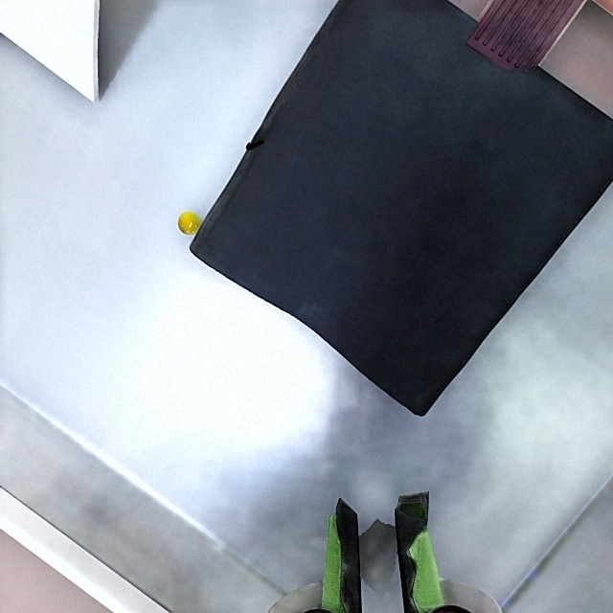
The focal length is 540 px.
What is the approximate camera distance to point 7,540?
18.0 centimetres

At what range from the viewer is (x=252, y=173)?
0.142 m

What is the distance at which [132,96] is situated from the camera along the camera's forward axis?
0.162 metres

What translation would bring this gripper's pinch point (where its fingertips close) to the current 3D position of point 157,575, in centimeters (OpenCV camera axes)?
(-6.3, 1.2, 0.5)

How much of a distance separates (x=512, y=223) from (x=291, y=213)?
0.185 ft

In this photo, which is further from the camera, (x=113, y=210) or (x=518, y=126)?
(x=113, y=210)

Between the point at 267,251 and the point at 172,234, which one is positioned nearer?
the point at 267,251

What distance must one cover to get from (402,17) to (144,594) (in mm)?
167

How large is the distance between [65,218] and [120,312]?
0.033 m

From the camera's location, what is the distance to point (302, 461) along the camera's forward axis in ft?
0.553

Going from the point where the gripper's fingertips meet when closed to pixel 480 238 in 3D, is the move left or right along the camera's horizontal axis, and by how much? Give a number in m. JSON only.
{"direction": "right", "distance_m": 0.024}

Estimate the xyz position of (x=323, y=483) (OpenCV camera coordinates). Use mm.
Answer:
(5, 55, 169)

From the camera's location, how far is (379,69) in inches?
5.30

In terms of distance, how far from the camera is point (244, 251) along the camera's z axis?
0.145 metres

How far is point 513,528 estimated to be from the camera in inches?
6.53

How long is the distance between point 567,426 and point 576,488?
0.064ft

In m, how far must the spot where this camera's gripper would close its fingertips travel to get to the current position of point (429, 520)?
0.024

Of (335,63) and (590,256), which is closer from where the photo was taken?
(335,63)

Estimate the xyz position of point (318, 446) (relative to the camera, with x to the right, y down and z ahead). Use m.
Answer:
(0.004, 0.043, 0.168)

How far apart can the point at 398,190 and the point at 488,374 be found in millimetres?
64

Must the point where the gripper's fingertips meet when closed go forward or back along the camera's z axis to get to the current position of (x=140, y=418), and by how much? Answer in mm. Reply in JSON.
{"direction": "forward", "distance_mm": 19}

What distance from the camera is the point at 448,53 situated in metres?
0.132

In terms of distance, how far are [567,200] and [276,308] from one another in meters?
0.084

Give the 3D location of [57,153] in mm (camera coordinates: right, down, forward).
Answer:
(-76, -47, 165)

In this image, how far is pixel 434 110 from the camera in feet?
0.441
